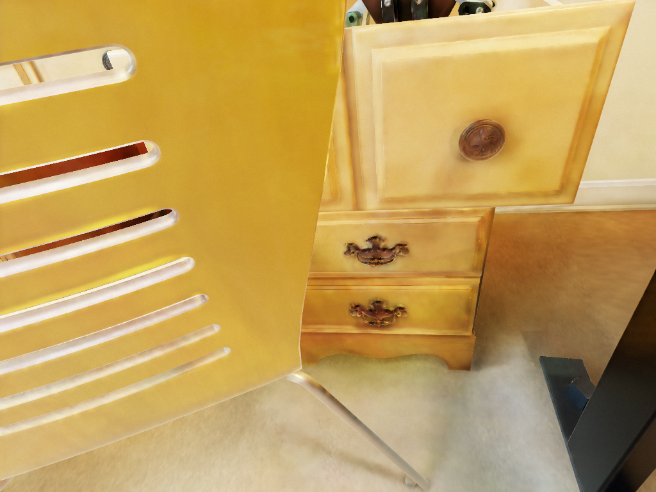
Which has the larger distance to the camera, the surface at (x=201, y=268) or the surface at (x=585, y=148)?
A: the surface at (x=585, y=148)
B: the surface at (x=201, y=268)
A: the surface at (x=585, y=148)
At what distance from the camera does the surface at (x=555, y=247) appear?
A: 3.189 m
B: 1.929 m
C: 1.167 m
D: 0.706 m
C: 1.167 m
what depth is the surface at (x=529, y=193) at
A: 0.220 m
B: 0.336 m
B: 0.336 m
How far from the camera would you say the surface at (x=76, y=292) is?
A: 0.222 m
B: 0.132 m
A: 0.222 m
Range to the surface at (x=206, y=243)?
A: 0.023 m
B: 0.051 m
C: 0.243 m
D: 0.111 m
C: 0.243 m
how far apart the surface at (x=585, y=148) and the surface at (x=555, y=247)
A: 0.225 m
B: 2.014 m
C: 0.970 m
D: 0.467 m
C: 0.970 m
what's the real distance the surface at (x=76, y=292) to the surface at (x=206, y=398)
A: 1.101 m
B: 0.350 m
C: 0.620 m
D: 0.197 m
D: 0.197 m
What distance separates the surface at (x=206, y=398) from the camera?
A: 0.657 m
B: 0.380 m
B: 0.380 m
